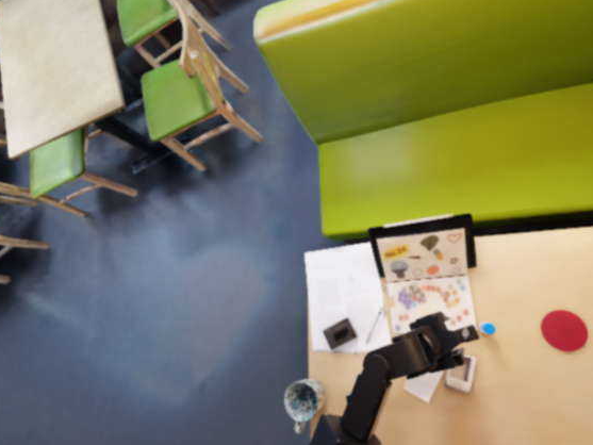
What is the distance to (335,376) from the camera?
3.108 ft

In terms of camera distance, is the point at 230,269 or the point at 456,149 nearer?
the point at 456,149

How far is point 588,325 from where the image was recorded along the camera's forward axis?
78.1 cm

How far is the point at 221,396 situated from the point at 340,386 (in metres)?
1.098

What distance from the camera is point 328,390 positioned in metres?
0.946

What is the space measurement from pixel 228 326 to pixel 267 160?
0.939 m

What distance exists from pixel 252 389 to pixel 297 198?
98.3 cm

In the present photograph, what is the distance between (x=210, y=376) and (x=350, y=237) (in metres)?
1.086

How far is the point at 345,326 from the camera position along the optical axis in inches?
37.21

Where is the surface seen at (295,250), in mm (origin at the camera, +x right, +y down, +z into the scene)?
(-3, 147, 1860)

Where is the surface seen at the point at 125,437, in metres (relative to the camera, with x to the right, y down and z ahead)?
(-0.906, 1.136, 1.956)

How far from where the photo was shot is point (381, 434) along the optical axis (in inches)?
34.62

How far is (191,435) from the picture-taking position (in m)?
1.829

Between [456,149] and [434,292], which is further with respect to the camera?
[456,149]

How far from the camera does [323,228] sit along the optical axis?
4.485 feet

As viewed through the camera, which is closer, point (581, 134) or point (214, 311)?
point (581, 134)

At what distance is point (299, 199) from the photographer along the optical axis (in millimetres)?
1919
